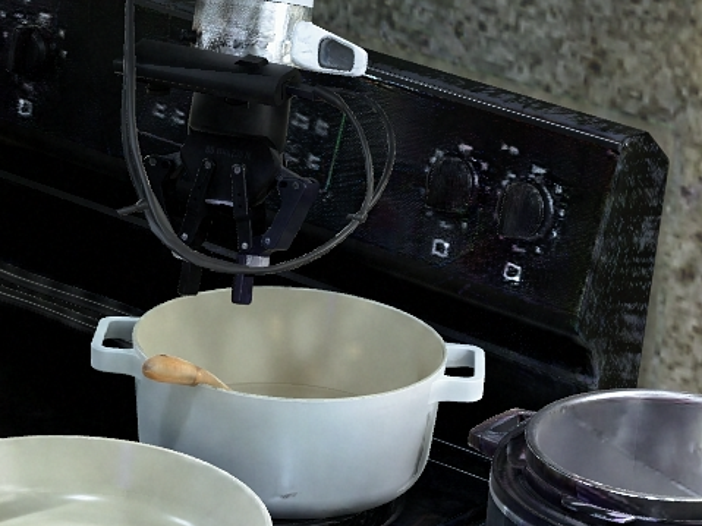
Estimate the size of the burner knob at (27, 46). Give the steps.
True span ≈ 4.4 cm
Endpoints: (27, 26), (27, 75)
Span in pixels = 75 - 26 = 49 px
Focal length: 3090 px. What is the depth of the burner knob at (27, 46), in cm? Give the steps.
Depth = focal length × true span / span in pixels = 3090 × 4.4 / 49 = 277.5 cm
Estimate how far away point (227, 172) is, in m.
2.333
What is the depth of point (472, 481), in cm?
248.0
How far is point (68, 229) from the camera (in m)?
2.799
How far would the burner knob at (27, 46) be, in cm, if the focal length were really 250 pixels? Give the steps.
Depth = focal length × true span / span in pixels = 250 × 4.4 / 49 = 22.4 cm
